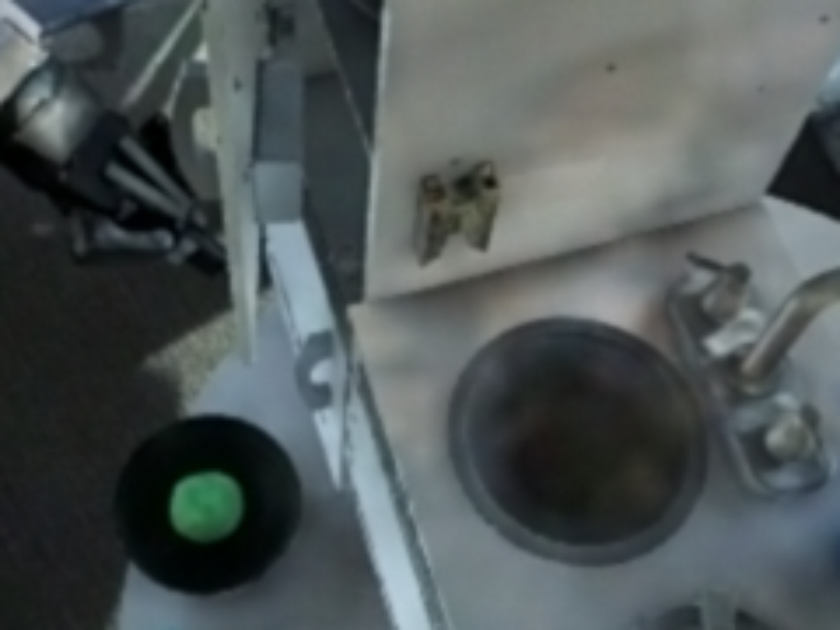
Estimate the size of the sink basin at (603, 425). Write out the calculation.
True size ≈ 16.3 cm
Opposite edges: (448, 441), (707, 441)
Apparent size = 707 - 448 = 259 px
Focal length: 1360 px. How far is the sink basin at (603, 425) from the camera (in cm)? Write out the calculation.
Depth = focal length * true size / apparent size = 1360 * 16.3 / 259 = 85.6 cm
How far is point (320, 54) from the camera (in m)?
1.06
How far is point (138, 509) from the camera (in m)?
1.26
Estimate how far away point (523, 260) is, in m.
0.91
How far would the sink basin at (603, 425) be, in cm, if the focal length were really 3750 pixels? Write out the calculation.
Depth = focal length * true size / apparent size = 3750 * 16.3 / 259 = 236.0 cm
